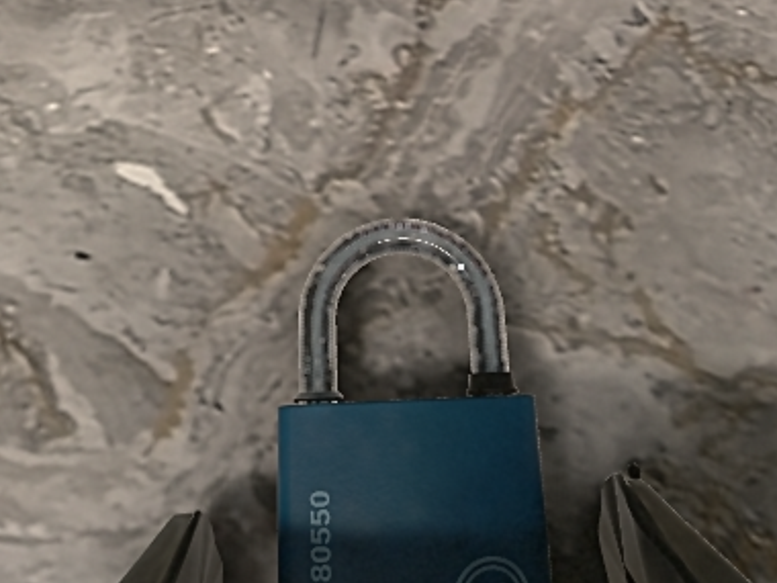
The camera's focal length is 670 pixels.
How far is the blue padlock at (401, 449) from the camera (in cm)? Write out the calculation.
Physical span ~ 3.6 cm
Edges: (278, 449), (539, 449)
Apparent span = 539 - 278 = 261 px
Depth = focal length * physical span / apparent span = 670 * 3.6 / 261 = 9.2 cm
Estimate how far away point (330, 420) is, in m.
0.092
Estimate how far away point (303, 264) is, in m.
0.113
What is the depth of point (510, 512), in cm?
9.1
